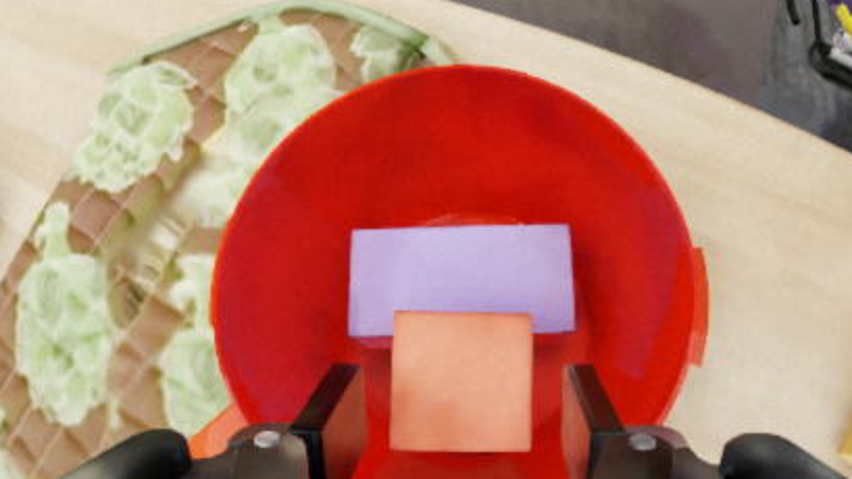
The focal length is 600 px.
- How much is the width of the red block located at (475, 388), in centimeters? Roughly is fine.
- 4cm
